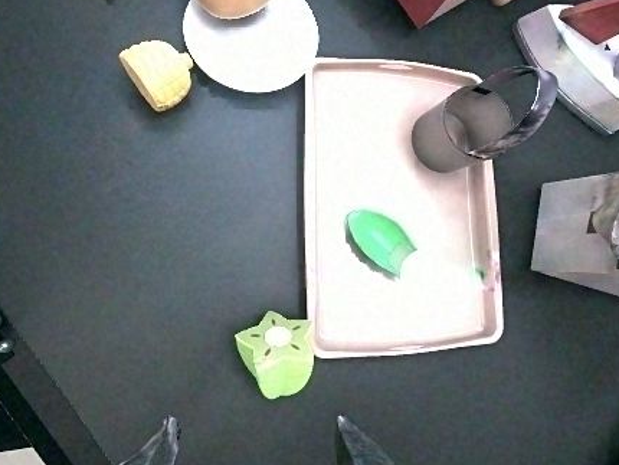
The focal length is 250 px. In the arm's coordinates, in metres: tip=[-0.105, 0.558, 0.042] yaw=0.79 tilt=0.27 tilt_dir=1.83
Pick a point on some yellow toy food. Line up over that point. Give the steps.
Yellow toy food: at (166, 72)
Spot straight below the gripper: (252, 360)
Error right in the picture ≈ -0.053 m
Error up in the picture ≈ 0.170 m
Picture right, in the arm's axes = (cos(yaw), sin(yaw)) = (cos(0.79), sin(0.79)) = (0.704, 0.710)
Picture up, in the arm's axes = (-sin(yaw), cos(yaw)) = (-0.710, 0.704)
Move = error right * picture right + error up * picture up = -0.053 * (0.704, 0.710) + 0.170 * (-0.710, 0.704) = (-0.158, 0.082) m
Target = tip + move = (-0.105, 0.558) + (-0.158, 0.082) = (-0.263, 0.640) m
Distance to move = sqrt((-0.158)^2 + 0.082^2) = 0.178 m
Lined up to begin with (within 0.02 m)? 0.178 >= 0.02, so no
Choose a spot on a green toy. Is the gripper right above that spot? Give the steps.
Green toy: at (281, 370)
Spot straight below the gripper: (252, 360)
Error right in the picture ≈ 0.015 m
Error up in the picture ≈ -0.001 m
Picture right, in the arm's axes = (cos(yaw), sin(yaw)) = (cos(0.79), sin(0.79)) = (0.704, 0.710)
Picture up, in the arm's axes = (-sin(yaw), cos(yaw)) = (-0.710, 0.704)
Move = error right * picture right + error up * picture up = 0.015 * (0.704, 0.710) + (-0.001) * (-0.710, 0.704) = (0.011, 0.010) m
Target = tip + move = (-0.105, 0.558) + (0.011, 0.010) = (-0.094, 0.568) m
Distance to move = sqrt(0.011^2 + 0.010^2) = 0.015 m
Lined up (within 0.02 m)? 0.015 < 0.02, so yes
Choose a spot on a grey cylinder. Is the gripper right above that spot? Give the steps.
Grey cylinder: at (488, 114)
Spot straight below the gripper: (252, 360)
Error right in the picture ≈ 0.174 m
Error up in the picture ≈ 0.164 m
Picture right, in the arm's axes = (cos(yaw), sin(yaw)) = (cos(0.79), sin(0.79)) = (0.704, 0.710)
Picture up, in the arm's axes = (-sin(yaw), cos(yaw)) = (-0.710, 0.704)
Move = error right * picture right + error up * picture up = 0.174 * (0.704, 0.710) + 0.164 * (-0.710, 0.704) = (0.006, 0.239) m
Target = tip + move = (-0.105, 0.558) + (0.006, 0.239) = (-0.099, 0.797) m
Distance to move = sqrt(0.006^2 + 0.239^2) = 0.239 m
Lined up (within 0.02 m)? 0.239 >= 0.02, so no
